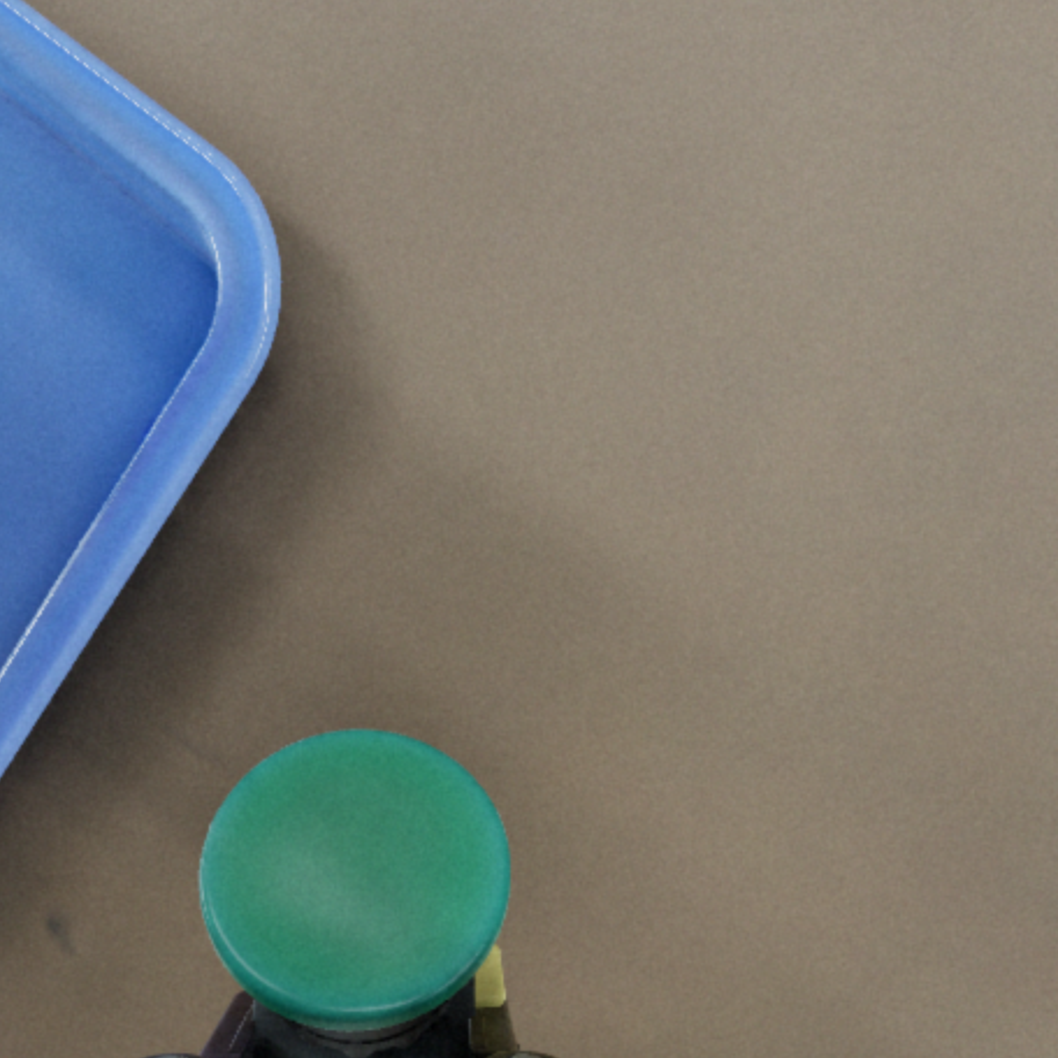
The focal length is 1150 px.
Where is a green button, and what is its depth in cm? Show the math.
Position in the image: (319, 836)
Edge pixels: (208, 933), (496, 946)
Size in the image = sqrt((496 - 208)^2 + (946 - 933)^2) = 288 px
Actual size: about 3.3 cm
Depth = focal length * actual size / size in the image = 1150 * 3.3 / 288 = 13.2 cm
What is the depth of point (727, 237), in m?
0.247
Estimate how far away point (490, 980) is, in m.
0.167
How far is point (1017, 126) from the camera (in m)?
0.228
